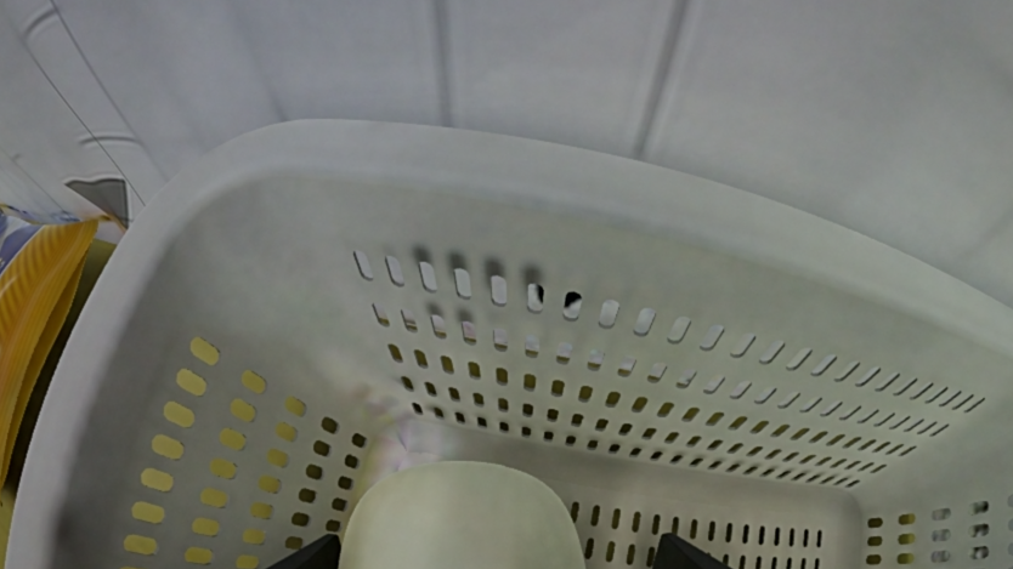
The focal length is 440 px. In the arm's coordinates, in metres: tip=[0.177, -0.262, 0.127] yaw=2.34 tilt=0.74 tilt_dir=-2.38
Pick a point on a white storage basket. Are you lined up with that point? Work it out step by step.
White storage basket: at (265, 272)
Going straight down, the gripper lands at: (498, 556)
Offset right in the picture ≈ -0.053 m
Offset up in the picture ≈ 0.058 m
Picture right, in the arm's axes = (cos(yaw), sin(yaw)) = (cos(2.34), sin(2.34)) = (-0.696, 0.718)
Picture up, in the arm's axes = (-sin(yaw), cos(yaw)) = (-0.718, -0.696)
Move = offset right × picture right + offset up × picture up = -0.053 × (-0.696, 0.718) + 0.058 × (-0.718, -0.696) = (-0.005, -0.078) m
Goal = tip + move = (0.177, -0.262) + (-0.005, -0.078) = (0.172, -0.340) m
Length of the move = √((-0.005)² + (-0.078)²) = 0.078 m
Lined up (within 0.02 m)? 0.078 ≥ 0.02, so no
